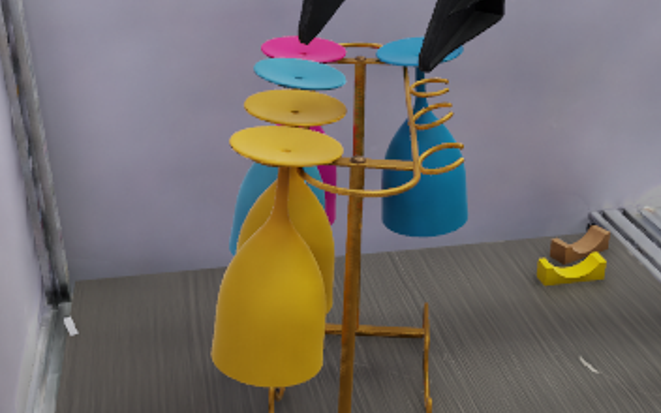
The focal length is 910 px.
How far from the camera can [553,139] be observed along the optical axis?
122.9 centimetres

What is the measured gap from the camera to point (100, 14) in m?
1.040

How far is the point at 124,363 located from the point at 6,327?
137mm

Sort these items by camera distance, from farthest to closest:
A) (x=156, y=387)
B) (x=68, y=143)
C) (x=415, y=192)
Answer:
1. (x=68, y=143)
2. (x=156, y=387)
3. (x=415, y=192)

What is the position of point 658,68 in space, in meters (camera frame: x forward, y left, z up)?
(1.216, -0.421, 0.177)

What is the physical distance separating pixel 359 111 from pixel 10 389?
43.6cm

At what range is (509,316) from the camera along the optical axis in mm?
1048

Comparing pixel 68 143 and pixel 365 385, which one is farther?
pixel 68 143

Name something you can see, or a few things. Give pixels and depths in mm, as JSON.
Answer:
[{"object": "yellow wine glass", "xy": [282, 291], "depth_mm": 615}, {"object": "blue wine glass", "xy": [323, 76], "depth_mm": 756}, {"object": "yellow block", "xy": [588, 271], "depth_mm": 1113}]

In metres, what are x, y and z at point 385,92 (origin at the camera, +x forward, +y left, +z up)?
(1.153, -0.068, 0.141)

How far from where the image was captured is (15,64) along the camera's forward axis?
3.359 ft

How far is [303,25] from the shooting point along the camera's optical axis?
621mm

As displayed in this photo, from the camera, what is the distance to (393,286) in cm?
111.0

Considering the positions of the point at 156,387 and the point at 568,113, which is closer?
the point at 156,387

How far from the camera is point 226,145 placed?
113.8 centimetres

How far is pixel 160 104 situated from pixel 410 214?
15.64 inches

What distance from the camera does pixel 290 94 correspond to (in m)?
0.700

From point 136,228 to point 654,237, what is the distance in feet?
2.212
